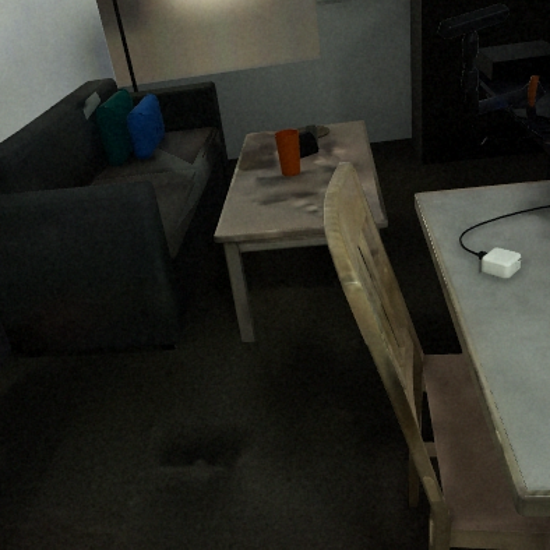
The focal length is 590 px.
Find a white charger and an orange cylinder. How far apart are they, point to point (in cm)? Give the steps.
White charger: at (508, 260), depth ~ 90.1 cm
Orange cylinder: at (285, 161), depth ~ 223.2 cm
Gap in the image plane ~ 45.8 cm
Depth gap = 223.2 - 90.1 = 133.1 cm
Distance = sqrt(gap in the image plane**2 + depth gap**2) = sqrt(45.8**2 + 133.1**2) = 140.8 cm
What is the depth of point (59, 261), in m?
1.990
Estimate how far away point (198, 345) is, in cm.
217.6
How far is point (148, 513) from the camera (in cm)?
156.5
